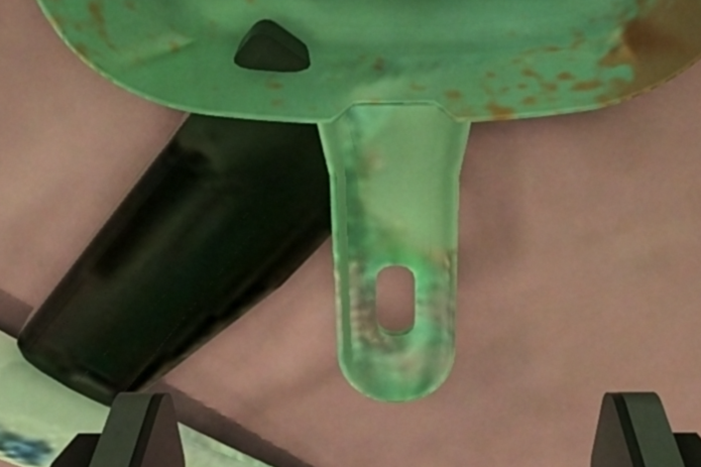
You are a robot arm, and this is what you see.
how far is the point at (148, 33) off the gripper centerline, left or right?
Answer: Left by 56 mm.
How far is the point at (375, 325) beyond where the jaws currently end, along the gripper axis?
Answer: 72 mm.
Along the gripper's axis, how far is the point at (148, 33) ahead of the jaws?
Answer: 95 mm.
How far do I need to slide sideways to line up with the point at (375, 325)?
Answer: Left by 4 mm.
